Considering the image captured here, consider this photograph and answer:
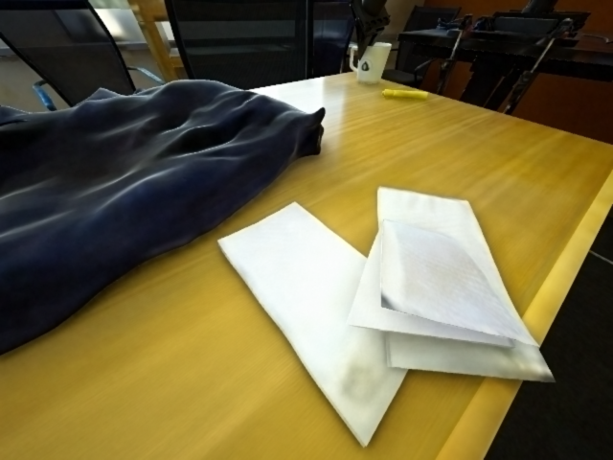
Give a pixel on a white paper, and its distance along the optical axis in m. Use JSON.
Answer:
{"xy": [346, 367], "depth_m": 0.132}

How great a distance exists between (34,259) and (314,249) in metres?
0.227

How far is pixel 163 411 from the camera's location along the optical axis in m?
0.123

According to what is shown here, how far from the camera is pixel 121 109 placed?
0.281 metres

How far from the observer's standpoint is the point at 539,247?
20.9 cm

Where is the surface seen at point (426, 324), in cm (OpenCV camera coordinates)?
(8.5, 6.7, 13.0)

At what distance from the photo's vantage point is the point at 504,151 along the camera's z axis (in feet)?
1.129

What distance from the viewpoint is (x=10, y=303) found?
5.40 inches

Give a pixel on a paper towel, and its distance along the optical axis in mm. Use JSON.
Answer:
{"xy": [440, 292], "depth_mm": 128}

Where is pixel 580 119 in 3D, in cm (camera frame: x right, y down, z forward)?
(185.0, -74.6, 123.8)

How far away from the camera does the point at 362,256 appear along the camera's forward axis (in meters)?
0.196

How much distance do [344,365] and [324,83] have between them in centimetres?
76.0

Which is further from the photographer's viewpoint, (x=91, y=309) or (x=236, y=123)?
(x=236, y=123)

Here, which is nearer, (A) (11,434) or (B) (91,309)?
(A) (11,434)

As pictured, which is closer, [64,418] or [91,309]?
[64,418]

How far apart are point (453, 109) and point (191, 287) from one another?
68.6cm

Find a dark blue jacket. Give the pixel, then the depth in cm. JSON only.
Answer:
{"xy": [99, 213], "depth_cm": 17.1}

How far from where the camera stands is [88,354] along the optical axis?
0.142m

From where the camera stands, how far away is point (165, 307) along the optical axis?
164 millimetres

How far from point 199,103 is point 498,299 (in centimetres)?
43.8

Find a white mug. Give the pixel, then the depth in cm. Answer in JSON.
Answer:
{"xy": [368, 65], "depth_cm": 56.9}
